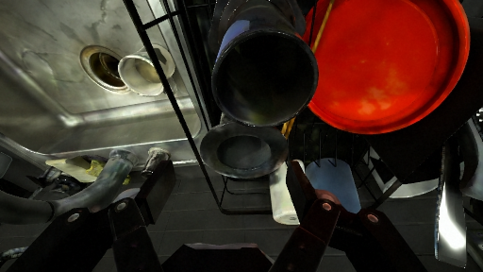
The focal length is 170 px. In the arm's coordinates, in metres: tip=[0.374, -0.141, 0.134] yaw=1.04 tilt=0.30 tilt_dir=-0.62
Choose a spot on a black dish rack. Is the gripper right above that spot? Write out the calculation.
Black dish rack: at (144, 41)
Spot straight below the gripper: (238, 80)
Error right in the image ≈ -0.068 m
Error up in the image ≈ 0.071 m
Image right, in the arm's axes = (cos(yaw), sin(yaw)) = (cos(1.04), sin(1.04)) = (0.506, 0.862)
Image up, in the arm's axes = (-sin(yaw), cos(yaw)) = (-0.862, 0.506)
Move = error right × image right + error up × image up = -0.068 × (0.506, 0.862) + 0.071 × (-0.862, 0.506) = (-0.096, -0.023) m
Target = tip + move = (0.374, -0.141) + (-0.096, -0.023) = (0.278, -0.164) m
Length of the move = √((-0.096)² + (-0.023)²) = 0.099 m
Lined up (within 0.02 m)? 0.099 ≥ 0.02, so no
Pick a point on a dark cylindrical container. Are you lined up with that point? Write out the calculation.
Dark cylindrical container: at (254, 86)
Spot straight below the gripper: (238, 80)
Error right in the image ≈ 0.019 m
Error up in the image ≈ 0.030 m, after correcting for the viewing angle (in raw pixels, the point is below the landing spot)
Image right, in the arm's axes = (cos(yaw), sin(yaw)) = (cos(1.04), sin(1.04)) = (0.506, 0.862)
Image up, in the arm's axes = (-sin(yaw), cos(yaw)) = (-0.862, 0.506)
Move = error right × image right + error up × image up = 0.019 × (0.506, 0.862) + 0.030 × (-0.862, 0.506) = (-0.016, 0.032) m
Target = tip + move = (0.374, -0.141) + (-0.016, 0.032) = (0.358, -0.109) m
Length of the move = √((-0.016)² + 0.032²) = 0.036 m
Lined up (within 0.02 m)? 0.036 ≥ 0.02, so no
